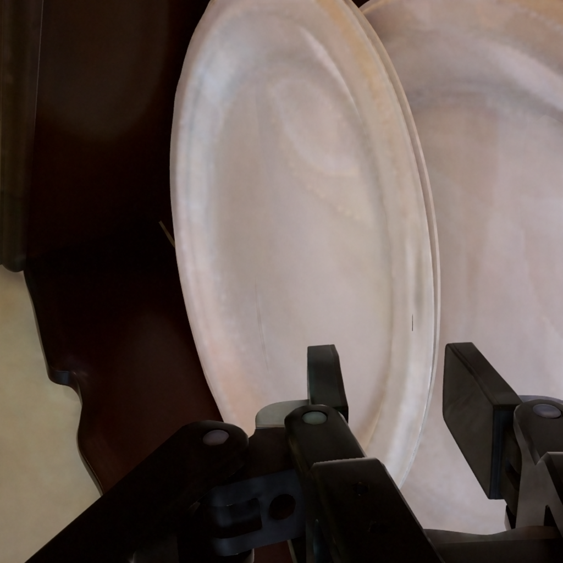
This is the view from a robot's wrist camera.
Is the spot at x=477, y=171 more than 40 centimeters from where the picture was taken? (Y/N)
N
